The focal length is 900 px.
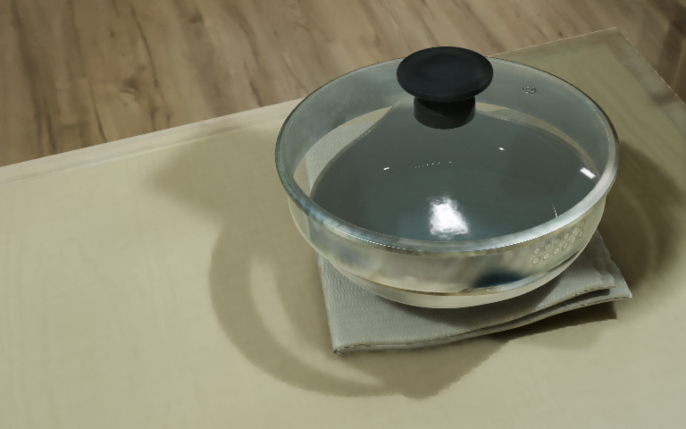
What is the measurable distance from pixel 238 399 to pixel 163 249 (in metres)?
0.131

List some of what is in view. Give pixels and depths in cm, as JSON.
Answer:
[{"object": "clear glass lid", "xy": [378, 181], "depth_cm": 50.1}]

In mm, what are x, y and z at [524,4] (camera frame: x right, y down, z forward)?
(422, -486, 2100)

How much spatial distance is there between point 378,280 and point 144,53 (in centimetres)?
162.5

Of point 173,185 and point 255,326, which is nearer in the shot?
point 255,326

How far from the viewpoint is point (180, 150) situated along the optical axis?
0.678 meters

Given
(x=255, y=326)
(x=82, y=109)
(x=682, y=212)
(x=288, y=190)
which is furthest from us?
(x=82, y=109)

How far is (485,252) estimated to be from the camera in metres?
0.470

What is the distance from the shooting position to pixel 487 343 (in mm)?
556

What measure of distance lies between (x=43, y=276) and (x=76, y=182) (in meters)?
0.087

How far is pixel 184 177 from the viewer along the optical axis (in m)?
0.659

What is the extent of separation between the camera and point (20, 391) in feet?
1.774

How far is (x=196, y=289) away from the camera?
0.590 metres

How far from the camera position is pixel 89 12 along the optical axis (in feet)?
6.940

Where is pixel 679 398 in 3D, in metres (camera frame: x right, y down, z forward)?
(0.196, 0.107, 0.528)

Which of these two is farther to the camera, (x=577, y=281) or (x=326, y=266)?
(x=326, y=266)

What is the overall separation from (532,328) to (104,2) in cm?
181.4

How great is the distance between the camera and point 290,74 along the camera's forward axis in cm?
194.8
